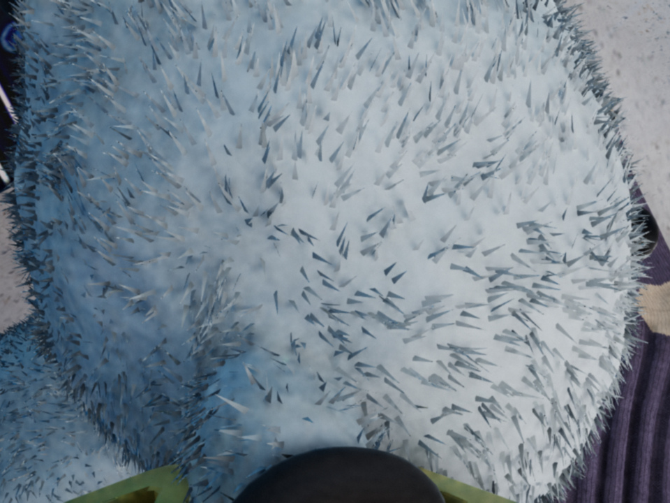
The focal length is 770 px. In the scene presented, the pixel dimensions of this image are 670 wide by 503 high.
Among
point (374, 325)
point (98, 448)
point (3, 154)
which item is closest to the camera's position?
point (374, 325)

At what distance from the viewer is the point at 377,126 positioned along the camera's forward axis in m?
0.085

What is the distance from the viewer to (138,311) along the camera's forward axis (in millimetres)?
92

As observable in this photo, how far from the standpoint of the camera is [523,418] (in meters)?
0.091

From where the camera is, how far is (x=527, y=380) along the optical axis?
0.090 m

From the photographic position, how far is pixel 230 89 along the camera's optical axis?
85 mm

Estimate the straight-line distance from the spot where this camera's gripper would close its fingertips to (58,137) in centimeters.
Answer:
5.3

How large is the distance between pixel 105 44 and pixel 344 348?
0.047m

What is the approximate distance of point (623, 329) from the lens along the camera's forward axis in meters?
0.106

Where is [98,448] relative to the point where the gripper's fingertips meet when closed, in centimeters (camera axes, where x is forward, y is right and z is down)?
(7.2, -4.6, 1.3)

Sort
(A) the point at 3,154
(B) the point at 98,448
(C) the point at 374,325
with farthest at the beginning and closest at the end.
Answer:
(A) the point at 3,154, (B) the point at 98,448, (C) the point at 374,325

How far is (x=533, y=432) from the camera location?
9.3 cm

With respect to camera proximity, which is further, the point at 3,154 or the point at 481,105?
the point at 3,154

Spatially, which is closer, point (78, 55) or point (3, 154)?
point (78, 55)

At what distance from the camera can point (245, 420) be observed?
7.2cm

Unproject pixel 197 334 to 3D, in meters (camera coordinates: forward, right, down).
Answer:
(0.087, -0.016, 0.010)

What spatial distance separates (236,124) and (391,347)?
3.0cm

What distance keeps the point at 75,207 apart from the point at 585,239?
0.062 meters

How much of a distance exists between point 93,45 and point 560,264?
63mm

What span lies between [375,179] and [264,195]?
0.040 ft

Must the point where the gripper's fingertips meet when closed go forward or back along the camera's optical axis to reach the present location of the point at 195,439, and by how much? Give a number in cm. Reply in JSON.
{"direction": "back", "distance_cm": 1.8}

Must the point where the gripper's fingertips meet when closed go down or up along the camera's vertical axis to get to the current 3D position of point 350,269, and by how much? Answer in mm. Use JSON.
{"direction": "up", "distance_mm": 28}

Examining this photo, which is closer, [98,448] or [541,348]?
[541,348]

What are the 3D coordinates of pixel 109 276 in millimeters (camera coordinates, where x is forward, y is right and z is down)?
(93, -27, 3)

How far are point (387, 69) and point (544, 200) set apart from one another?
24 mm

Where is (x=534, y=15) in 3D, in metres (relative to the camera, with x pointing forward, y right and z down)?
(0.101, 0.026, -0.031)

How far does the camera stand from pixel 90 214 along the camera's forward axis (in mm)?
89
